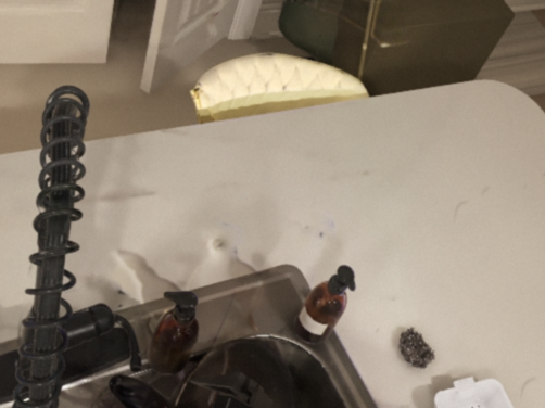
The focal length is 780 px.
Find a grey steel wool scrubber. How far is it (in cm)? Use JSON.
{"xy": [420, 357], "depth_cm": 119.9}
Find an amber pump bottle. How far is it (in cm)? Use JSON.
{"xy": [318, 313], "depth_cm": 110.0}
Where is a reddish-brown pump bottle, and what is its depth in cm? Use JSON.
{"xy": [175, 344], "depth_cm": 99.5}
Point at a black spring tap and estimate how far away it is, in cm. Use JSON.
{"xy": [79, 348], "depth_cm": 104.2}
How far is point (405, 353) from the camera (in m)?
1.202
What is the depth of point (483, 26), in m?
2.466
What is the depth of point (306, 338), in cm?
115.7
